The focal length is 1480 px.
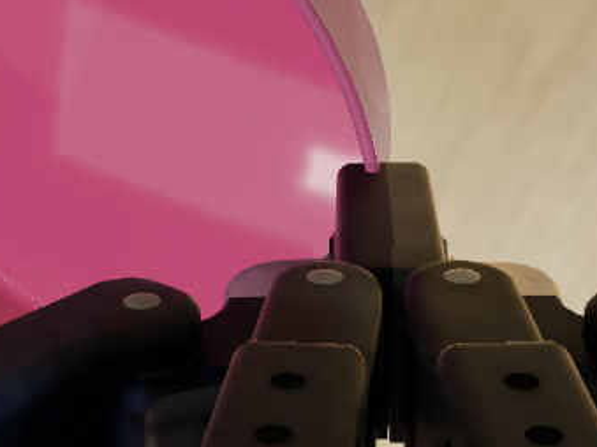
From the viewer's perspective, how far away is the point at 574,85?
323mm

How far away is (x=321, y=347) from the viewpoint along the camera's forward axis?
0.134m

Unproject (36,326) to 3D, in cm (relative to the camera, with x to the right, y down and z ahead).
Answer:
(-2.6, 1.0, 14.8)

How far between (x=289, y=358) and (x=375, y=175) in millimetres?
64

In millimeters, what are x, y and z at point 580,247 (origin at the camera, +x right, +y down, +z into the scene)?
(64, 5, 337)

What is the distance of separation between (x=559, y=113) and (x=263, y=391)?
213 mm

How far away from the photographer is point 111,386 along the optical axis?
15.1 centimetres

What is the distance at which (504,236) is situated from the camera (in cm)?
34.1

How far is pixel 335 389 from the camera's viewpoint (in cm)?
12.7

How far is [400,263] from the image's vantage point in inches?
6.57

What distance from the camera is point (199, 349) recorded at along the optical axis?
0.153 meters

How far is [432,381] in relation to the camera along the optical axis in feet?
0.457

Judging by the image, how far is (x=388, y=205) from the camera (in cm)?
18.3

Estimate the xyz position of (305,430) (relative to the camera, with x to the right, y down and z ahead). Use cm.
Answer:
(0.1, 1.7, 12.1)
